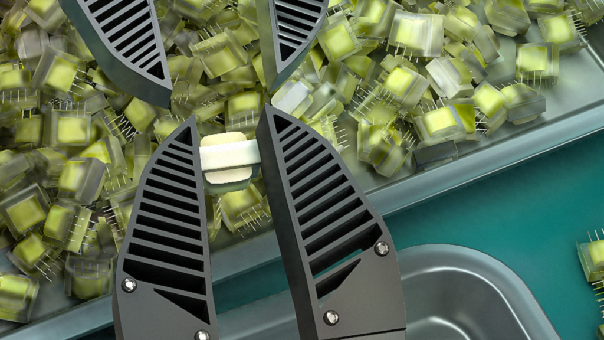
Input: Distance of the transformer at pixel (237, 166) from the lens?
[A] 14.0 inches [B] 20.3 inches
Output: B
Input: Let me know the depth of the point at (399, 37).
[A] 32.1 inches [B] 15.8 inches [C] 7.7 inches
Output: A
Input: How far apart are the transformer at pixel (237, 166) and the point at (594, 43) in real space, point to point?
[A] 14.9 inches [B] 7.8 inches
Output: A
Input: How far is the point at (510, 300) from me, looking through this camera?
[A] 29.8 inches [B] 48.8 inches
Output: A
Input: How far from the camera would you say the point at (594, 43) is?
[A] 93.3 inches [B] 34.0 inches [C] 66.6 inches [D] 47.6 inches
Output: B
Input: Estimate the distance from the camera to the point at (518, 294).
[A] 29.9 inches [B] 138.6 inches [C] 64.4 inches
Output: A
